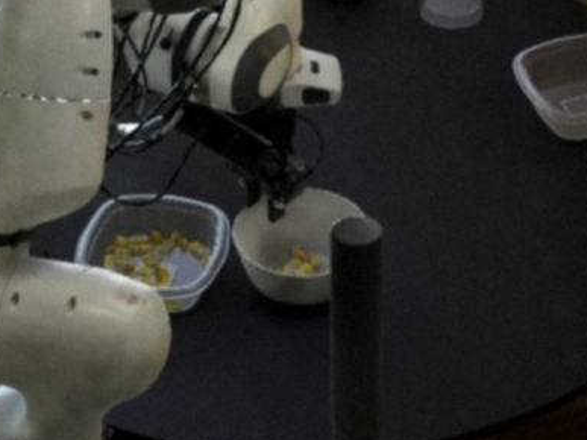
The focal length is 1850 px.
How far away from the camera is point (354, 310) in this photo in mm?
1174

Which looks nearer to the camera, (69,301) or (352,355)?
(352,355)

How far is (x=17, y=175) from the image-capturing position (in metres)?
1.474

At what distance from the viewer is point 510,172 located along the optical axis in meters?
2.381

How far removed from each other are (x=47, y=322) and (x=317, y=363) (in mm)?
678

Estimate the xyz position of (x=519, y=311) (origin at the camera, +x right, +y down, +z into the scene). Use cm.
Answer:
(26.6, 10.8, 218.4)

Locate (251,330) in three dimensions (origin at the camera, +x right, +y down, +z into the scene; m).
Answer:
(-0.050, 0.128, 2.164)

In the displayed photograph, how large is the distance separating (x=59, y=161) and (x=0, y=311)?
0.432ft

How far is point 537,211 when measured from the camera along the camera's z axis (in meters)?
2.321

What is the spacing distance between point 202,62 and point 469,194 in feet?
1.830

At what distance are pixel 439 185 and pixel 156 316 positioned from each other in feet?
2.993

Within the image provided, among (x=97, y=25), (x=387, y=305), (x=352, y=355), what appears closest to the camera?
(x=352, y=355)

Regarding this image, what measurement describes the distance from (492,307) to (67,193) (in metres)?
0.825

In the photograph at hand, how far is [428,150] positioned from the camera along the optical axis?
2416 mm

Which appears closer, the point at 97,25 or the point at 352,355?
the point at 352,355

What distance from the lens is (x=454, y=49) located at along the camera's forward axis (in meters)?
2.589

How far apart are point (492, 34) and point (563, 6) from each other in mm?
128

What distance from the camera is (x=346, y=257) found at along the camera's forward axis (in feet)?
3.763

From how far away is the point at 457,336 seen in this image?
215.3 centimetres

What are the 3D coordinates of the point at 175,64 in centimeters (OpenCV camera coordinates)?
(-12.2, -16.1, 191.3)

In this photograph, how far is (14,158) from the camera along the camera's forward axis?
147.2cm

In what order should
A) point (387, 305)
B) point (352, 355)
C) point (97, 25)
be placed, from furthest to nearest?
point (387, 305)
point (97, 25)
point (352, 355)
